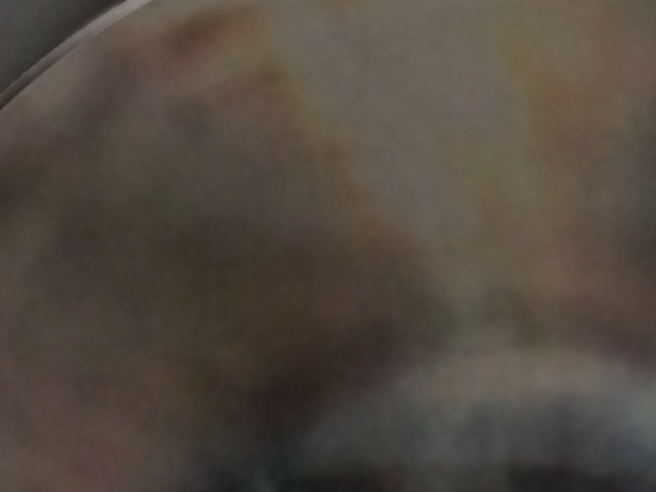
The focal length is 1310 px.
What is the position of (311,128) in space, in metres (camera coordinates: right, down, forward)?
(-0.001, -0.006, 0.066)

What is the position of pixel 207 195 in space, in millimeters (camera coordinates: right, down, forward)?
(-6, -3, 68)

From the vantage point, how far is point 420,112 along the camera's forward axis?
0.215ft

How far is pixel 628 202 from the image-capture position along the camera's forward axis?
65mm

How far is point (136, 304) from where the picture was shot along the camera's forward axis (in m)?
0.069

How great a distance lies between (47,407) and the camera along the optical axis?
0.071m

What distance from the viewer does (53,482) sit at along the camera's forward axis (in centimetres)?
7.2

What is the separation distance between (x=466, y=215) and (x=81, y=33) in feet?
0.071

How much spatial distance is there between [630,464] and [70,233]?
3.1 centimetres

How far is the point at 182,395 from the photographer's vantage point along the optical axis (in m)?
0.069

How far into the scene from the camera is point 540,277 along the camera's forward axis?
0.066m

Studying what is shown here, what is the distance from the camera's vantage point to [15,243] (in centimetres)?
7.0

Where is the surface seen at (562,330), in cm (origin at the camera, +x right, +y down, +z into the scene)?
(1.2, 0.4, 6.6)

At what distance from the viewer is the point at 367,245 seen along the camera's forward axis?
0.067m
